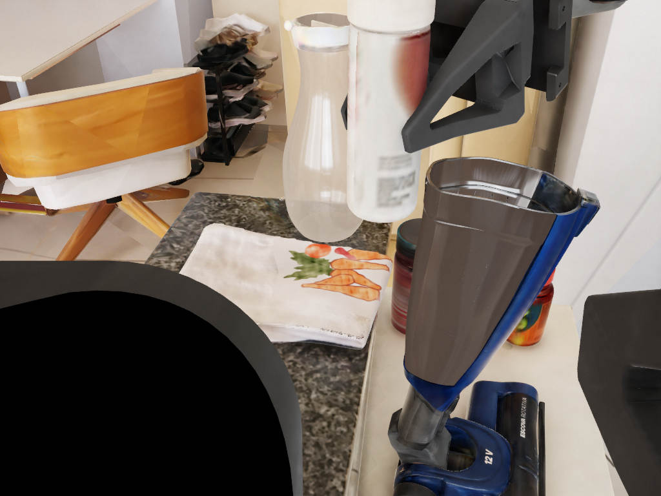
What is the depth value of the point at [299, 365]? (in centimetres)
Maybe 54.8 centimetres.

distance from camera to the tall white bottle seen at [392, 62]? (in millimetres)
It's roughly 278 millimetres from the lens.

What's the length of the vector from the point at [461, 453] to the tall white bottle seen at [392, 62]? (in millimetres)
About 464 millimetres.

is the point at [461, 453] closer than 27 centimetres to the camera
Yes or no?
No.

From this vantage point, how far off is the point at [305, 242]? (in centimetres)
About 67.9 centimetres.

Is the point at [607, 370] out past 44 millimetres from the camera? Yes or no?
Yes.

